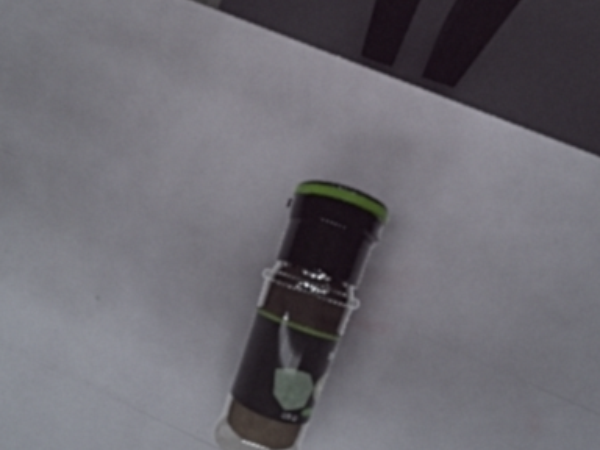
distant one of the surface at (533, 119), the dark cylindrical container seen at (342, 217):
The surface at (533, 119).
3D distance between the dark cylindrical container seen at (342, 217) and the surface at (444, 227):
0.067m.
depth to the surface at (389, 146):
0.186m.
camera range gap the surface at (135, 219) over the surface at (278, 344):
0.048m.
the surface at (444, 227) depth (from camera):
0.178m.
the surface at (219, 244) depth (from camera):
0.173m.
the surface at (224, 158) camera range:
0.183m.
